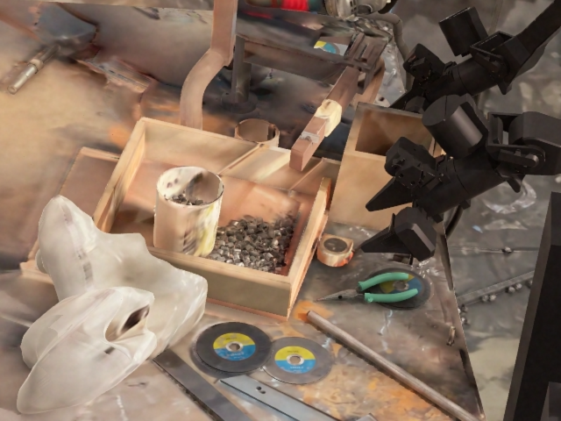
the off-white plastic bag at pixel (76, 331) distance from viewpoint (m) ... 2.6
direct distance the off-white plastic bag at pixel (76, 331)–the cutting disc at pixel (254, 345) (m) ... 0.3
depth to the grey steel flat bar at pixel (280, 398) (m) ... 2.7
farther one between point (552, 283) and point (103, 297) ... point (552, 283)
